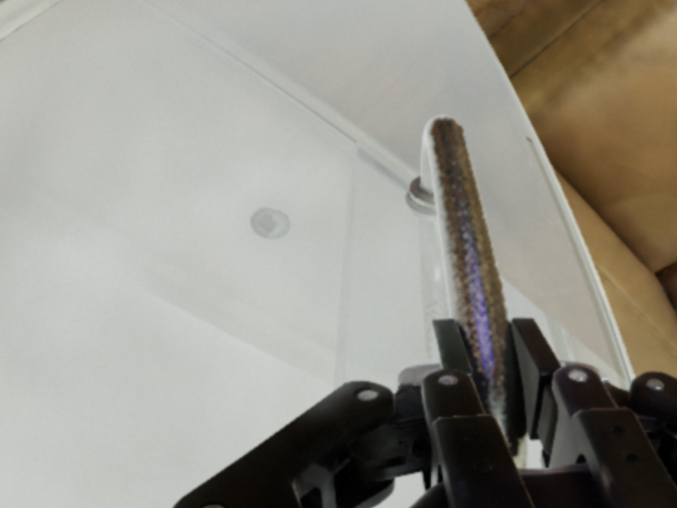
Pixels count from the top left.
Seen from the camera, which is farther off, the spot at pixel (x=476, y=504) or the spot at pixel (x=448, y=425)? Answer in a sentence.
That would be the spot at pixel (x=448, y=425).
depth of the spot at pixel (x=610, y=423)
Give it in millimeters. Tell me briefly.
Looks like 90 mm.
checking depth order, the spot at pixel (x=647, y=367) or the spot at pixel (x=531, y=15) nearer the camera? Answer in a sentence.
The spot at pixel (x=647, y=367) is closer.
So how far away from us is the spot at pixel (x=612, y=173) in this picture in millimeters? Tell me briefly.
Estimated at 828 mm.
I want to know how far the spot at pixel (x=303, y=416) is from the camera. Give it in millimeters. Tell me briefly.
Somewhere near 108 mm.
